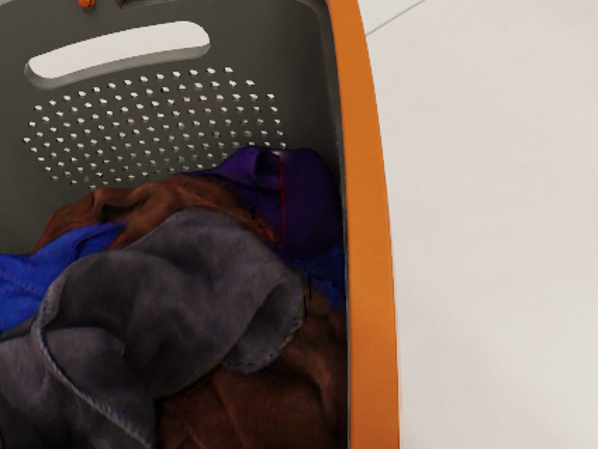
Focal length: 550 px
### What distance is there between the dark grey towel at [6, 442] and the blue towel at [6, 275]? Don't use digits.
Ninety-three millimetres.

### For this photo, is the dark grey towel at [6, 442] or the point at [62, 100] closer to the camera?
The dark grey towel at [6, 442].

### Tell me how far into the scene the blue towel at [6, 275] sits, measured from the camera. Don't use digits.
Two hundred seventy-seven millimetres.

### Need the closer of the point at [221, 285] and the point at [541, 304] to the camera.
The point at [221, 285].

